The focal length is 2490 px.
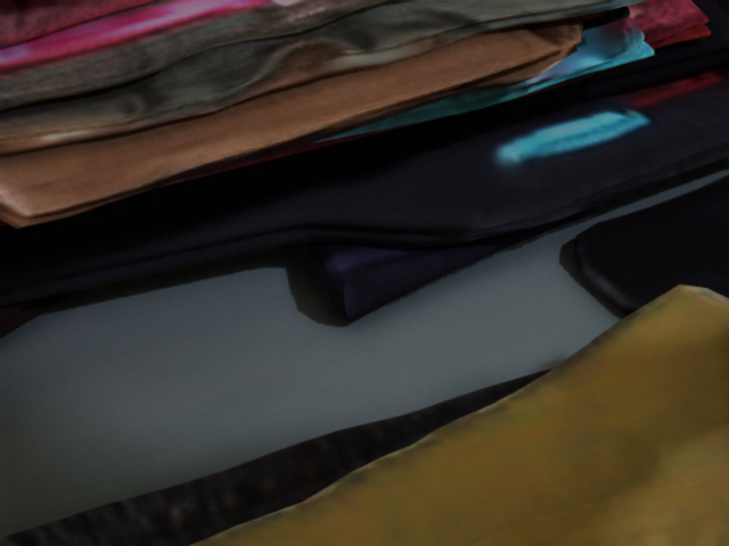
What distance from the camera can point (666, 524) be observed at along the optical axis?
0.654 m

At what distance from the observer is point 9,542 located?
26.29 inches

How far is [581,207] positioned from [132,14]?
0.162 meters

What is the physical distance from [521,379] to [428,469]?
6.0cm

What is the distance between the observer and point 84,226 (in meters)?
0.769

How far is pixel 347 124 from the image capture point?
2.385ft

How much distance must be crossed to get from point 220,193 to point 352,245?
0.045m

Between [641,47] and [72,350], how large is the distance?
206 millimetres

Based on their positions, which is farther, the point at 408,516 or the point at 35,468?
the point at 35,468

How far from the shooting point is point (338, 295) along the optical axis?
768mm

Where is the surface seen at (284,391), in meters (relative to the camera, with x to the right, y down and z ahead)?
(-0.024, 0.036, 0.748)

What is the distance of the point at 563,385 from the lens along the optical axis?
703 mm

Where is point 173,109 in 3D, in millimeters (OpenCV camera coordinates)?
(-55, -47, 714)

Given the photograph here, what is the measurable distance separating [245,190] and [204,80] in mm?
81

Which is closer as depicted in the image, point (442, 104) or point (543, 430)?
point (543, 430)

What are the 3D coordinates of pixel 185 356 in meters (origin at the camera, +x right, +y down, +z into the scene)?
(-0.055, 0.026, 0.763)

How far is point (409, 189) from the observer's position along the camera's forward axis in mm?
789

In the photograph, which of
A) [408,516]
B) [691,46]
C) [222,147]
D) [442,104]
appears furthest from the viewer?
[691,46]

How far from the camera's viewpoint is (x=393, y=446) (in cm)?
70.2

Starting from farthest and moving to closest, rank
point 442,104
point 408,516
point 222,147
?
point 442,104
point 222,147
point 408,516

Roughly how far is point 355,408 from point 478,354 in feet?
0.149

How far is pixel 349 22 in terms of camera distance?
743mm

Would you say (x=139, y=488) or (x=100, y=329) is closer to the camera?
(x=139, y=488)
